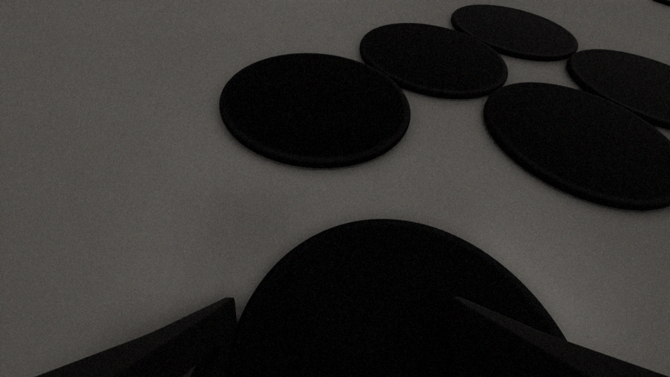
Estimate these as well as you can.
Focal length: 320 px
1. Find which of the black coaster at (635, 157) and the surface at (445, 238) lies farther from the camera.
the black coaster at (635, 157)
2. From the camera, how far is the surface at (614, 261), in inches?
5.3 in
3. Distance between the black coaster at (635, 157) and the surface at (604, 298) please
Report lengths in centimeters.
10.2 cm
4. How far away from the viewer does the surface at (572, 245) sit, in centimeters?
13.9 cm
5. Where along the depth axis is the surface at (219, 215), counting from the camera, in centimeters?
13.4 cm
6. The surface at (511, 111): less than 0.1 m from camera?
no
